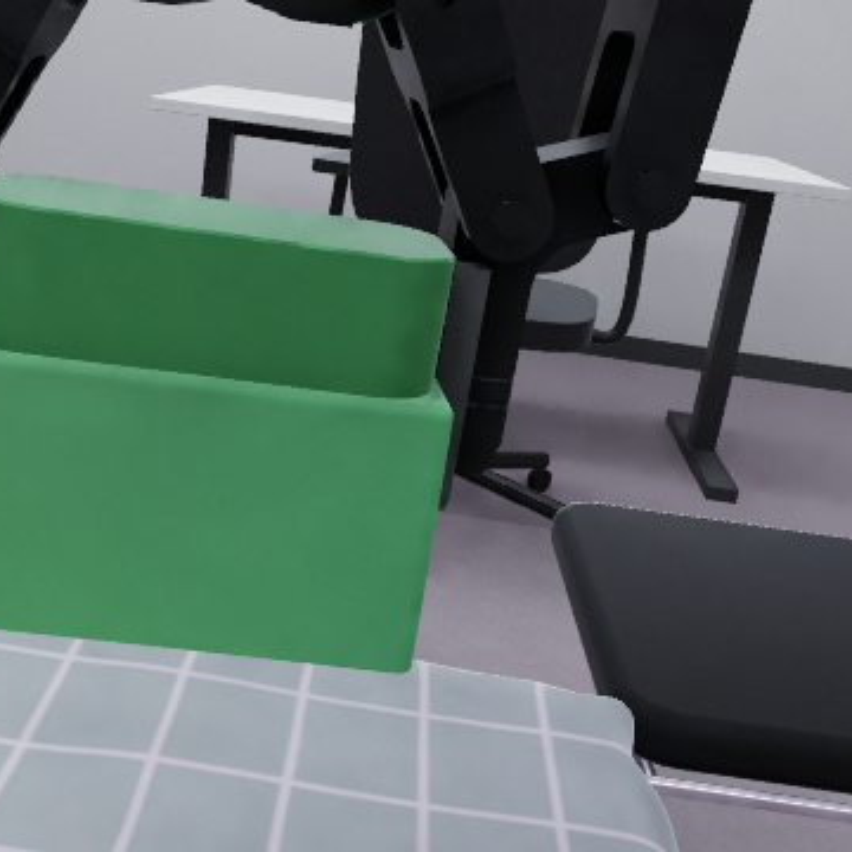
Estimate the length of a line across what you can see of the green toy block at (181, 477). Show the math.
Actual size ≈ 5.8 cm
Endpoints: (163, 648), (212, 199)
Apparent size = √((212 − 163)² + (648 − 199)²) = 452 px
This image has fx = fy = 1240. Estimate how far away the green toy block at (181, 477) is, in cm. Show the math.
Distance from the camera = focal length × actual size / apparent size = 1240 × 5.8 / 452 = 15.9 cm
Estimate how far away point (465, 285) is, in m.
0.17
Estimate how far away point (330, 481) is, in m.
0.15
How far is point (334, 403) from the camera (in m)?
0.15
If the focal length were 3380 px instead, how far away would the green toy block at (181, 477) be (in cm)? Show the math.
Distance from the camera = focal length × actual size / apparent size = 3380 × 5.8 / 452 = 43.4 cm
